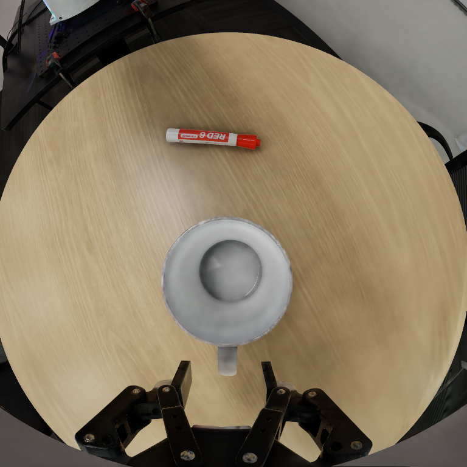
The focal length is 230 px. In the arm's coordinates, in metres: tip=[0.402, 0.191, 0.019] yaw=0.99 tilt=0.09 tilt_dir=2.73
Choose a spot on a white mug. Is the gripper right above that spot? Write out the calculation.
White mug: pixel (208, 294)
Where the gripper would land: (226, 366)
Gap right in the image ≈ -0.024 m
Gap up in the image ≈ 0.047 m
Image right, in the arm's axes = (cos(yaw), sin(yaw)) = (cos(0.99), sin(0.99)) = (0.549, 0.836)
Image up, in the arm's axes = (-sin(yaw), cos(yaw)) = (-0.836, 0.549)
Move = gap right × image right + gap up × image up = -0.024 × (0.549, 0.836) + 0.047 × (-0.836, 0.549) = (-0.052, 0.006) m
Goal = tip + move = (0.402, 0.191) + (-0.052, 0.006) = (0.350, 0.197) m
Distance to move = √((-0.052)² + 0.006²) = 0.052 m
Lined up (within 0.02 m)? 0.052 ≥ 0.02, so no
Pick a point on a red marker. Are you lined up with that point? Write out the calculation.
Red marker: pixel (219, 137)
Where the gripper would land: (226, 366)
Gap right in the image ≈ -0.013 m
Gap up in the image ≈ 0.235 m
Image right, in the arm's axes = (cos(yaw), sin(yaw)) = (cos(0.99), sin(0.99)) = (0.549, 0.836)
Image up, in the arm's axes = (-sin(yaw), cos(yaw)) = (-0.836, 0.549)
Move = gap right × image right + gap up × image up = -0.013 × (0.549, 0.836) + 0.235 × (-0.836, 0.549) = (-0.204, 0.118) m
Goal = tip + move = (0.402, 0.191) + (-0.204, 0.118) = (0.198, 0.309) m
Distance to move = √((-0.204)² + 0.118²) = 0.236 m
Lined up (within 0.02 m)? 0.236 ≥ 0.02, so no
